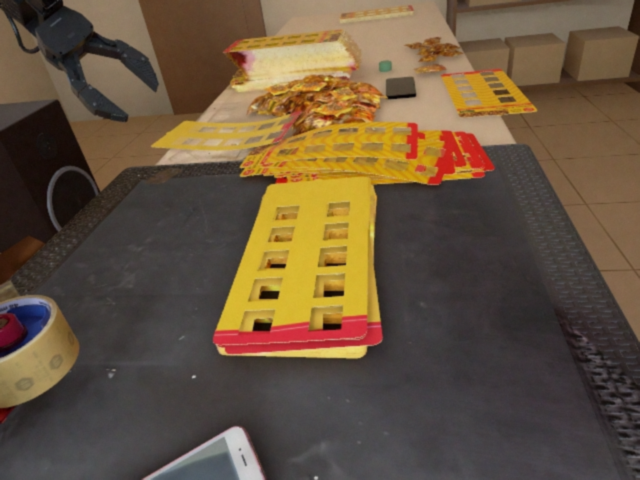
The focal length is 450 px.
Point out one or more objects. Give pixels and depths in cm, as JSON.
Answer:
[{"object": "black phone", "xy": [401, 83], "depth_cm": 121.3}, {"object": "yellow cardboard sheet", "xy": [373, 331], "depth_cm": 45.8}]

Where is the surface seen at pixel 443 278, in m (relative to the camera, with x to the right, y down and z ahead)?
(0.149, 0.046, 0.545)

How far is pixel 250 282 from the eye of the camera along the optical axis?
0.540 m

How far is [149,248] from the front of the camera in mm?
680

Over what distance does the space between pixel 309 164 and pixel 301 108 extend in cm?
34.4

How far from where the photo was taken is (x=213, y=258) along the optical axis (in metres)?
0.638

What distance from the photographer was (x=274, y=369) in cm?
46.3

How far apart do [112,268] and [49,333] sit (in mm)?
280

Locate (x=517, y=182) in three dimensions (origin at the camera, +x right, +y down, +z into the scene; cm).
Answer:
(31.0, -9.0, 70.9)

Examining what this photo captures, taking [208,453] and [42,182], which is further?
[42,182]

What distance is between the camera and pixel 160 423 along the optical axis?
0.427 metres

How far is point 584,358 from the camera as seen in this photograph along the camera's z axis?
1.407 feet

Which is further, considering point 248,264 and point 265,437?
point 248,264

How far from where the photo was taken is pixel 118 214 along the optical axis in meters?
0.782

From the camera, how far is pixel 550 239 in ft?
1.914

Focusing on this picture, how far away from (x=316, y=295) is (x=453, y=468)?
0.223 metres

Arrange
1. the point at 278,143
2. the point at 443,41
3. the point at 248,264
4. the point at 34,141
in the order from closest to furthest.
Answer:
the point at 248,264
the point at 278,143
the point at 443,41
the point at 34,141

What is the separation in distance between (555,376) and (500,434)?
3.34 inches
